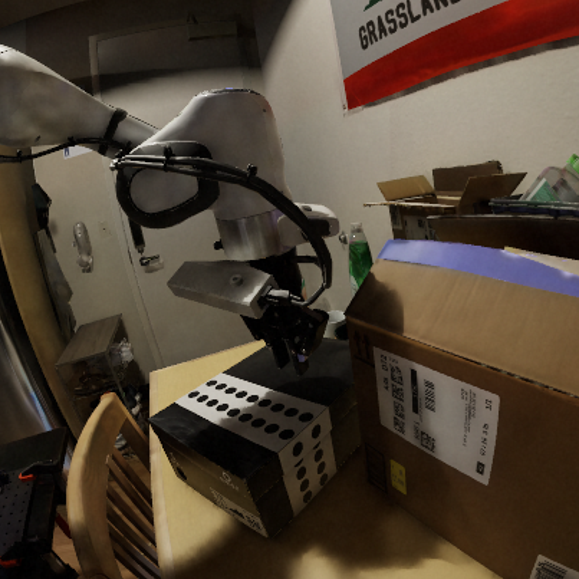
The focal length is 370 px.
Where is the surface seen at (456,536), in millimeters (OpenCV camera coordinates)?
(185, 279, 316)

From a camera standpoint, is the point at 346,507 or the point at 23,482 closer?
the point at 346,507

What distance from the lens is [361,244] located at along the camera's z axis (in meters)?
0.955

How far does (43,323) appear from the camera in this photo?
1.590 metres

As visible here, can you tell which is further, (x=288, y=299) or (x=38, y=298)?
(x=38, y=298)

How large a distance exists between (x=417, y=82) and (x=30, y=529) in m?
1.370

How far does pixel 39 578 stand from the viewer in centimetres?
31.8

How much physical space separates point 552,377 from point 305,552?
35.6cm

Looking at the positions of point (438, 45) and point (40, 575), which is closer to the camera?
point (40, 575)

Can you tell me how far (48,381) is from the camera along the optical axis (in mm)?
1470

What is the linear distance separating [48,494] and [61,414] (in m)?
1.256

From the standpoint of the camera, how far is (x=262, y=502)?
0.380 m

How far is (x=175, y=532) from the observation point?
423mm

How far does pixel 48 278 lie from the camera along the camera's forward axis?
1.802 metres

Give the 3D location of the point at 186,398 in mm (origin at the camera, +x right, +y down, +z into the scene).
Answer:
(-165, 170, 544)

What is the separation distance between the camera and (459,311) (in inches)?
11.21

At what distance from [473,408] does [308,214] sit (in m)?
0.247
